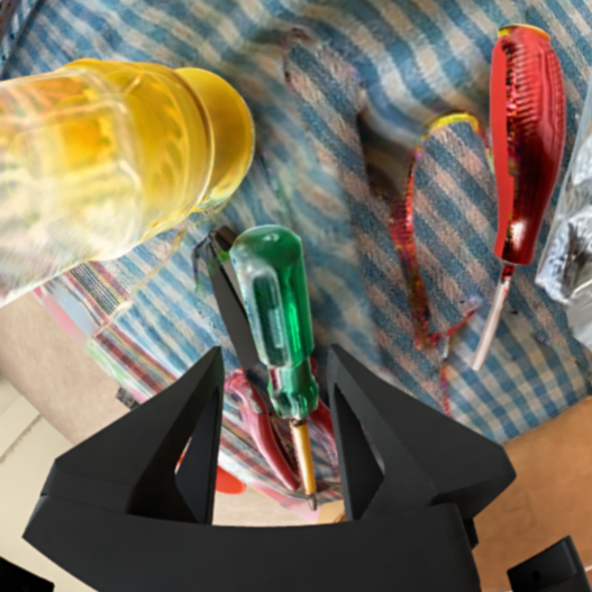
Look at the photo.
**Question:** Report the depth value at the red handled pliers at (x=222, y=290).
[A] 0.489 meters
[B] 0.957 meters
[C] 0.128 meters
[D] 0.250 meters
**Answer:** C

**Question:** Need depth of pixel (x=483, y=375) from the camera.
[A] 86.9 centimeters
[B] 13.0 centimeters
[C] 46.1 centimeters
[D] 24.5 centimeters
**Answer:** B

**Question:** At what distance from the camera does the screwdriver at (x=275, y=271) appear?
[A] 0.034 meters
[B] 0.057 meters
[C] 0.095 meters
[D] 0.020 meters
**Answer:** C

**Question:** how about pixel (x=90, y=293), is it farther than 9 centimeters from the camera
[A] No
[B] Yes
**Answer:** B

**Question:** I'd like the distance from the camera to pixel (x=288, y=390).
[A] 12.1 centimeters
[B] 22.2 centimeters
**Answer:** A

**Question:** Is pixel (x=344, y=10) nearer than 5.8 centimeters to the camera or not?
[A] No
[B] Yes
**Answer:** A

